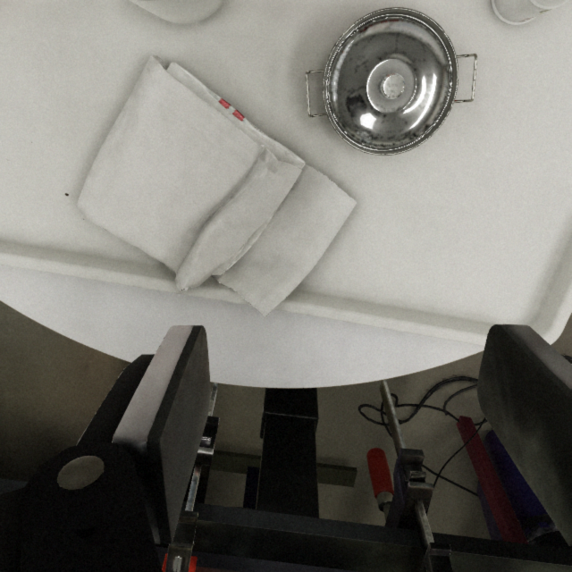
How far does the spot at (41, 341) lie from the point of view of this shot?
A) 29.1 cm
B) 62.6 cm
C) 134.6 cm

C

How far does the spot at (45, 214) lie from the point of view of this shot?
A) 62.7 cm
B) 41.5 cm

B

How far does the small steel pot at (397, 10) lie from the point of view of this shot?
A) 16.8 cm
B) 30.9 cm

B

